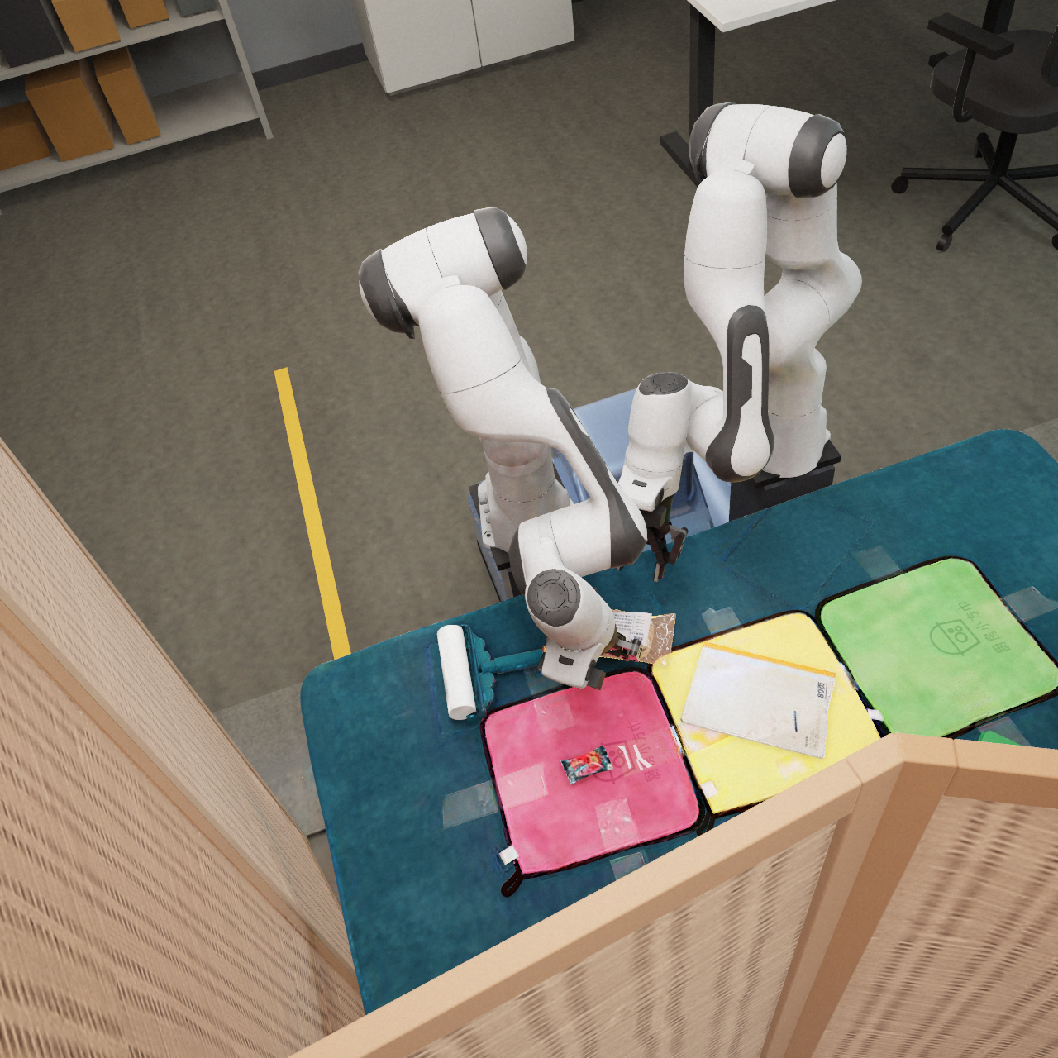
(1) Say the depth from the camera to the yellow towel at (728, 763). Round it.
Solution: 1.5 metres.
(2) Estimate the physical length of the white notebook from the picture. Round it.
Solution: 0.2 metres.
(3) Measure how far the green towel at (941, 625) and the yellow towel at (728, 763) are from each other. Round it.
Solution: 0.4 metres.
